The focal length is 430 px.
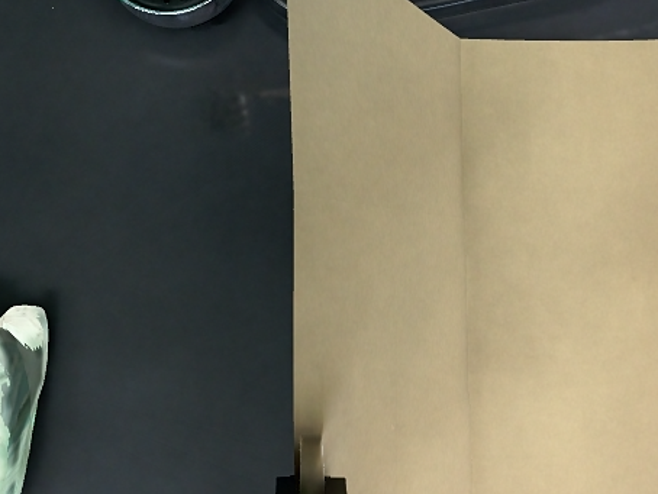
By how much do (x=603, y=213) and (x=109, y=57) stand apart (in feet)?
1.107

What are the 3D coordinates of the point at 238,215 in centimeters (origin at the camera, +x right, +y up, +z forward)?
(-6.0, 2.0, 27.7)

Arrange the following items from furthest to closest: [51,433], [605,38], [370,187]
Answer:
1. [605,38]
2. [51,433]
3. [370,187]

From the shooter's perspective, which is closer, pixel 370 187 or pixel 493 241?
pixel 370 187

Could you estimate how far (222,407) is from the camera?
0.889 ft

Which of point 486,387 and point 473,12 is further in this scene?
point 473,12

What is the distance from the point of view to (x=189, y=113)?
27.9 centimetres

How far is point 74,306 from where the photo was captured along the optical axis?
0.271 meters

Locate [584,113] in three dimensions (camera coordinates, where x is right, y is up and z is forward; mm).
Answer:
(162, 84, 285)

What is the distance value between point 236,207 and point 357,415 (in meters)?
0.153

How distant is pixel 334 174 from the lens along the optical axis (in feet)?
0.590

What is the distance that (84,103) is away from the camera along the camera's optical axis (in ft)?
0.910

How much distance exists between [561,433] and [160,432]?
10.16 inches

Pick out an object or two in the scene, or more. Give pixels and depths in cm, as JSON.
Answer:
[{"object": "round black tray", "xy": [157, 18], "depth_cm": 24.8}]

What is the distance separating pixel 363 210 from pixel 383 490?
136 millimetres

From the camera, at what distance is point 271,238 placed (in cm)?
27.7

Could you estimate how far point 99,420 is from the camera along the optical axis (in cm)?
26.8

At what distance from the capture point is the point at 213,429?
0.886 feet
